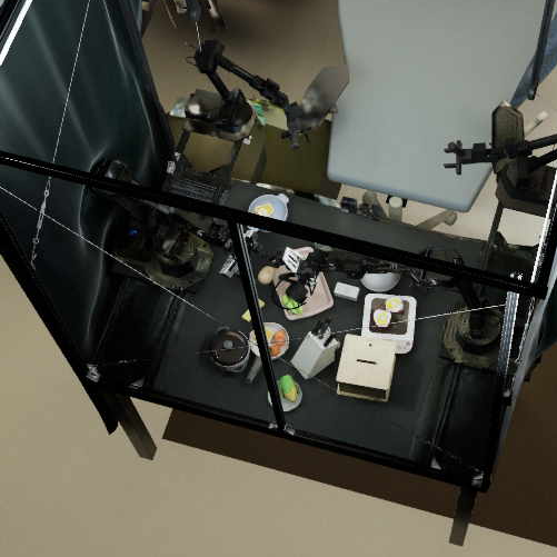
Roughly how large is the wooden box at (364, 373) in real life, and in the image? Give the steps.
True size ≈ 18.3 cm
Opposite edges: (360, 399), (371, 338)
Apparent size = √((371 - 360)² + (399 - 338)²) = 62 px
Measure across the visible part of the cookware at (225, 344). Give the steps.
True size ≈ 11.3 cm
Opposite edges: (215, 334), (242, 361)
Apparent size = √((242 - 215)² + (361 - 334)²) = 38 px
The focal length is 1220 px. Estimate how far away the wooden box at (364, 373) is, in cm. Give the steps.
Distance from the camera = focal length × true size / apparent size = 1220 × 18.3 / 62 = 360.1 cm
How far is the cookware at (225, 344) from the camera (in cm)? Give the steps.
Distance from the camera = focal length × true size / apparent size = 1220 × 11.3 / 38 = 362.8 cm
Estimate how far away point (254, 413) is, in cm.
353.7
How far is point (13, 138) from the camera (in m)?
2.741
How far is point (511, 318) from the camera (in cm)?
242.7
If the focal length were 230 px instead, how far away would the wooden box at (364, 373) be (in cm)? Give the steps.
Distance from the camera = focal length × true size / apparent size = 230 × 18.3 / 62 = 67.9 cm
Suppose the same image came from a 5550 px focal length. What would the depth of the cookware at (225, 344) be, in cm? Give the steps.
Distance from the camera = focal length × true size / apparent size = 5550 × 11.3 / 38 = 1650.4 cm
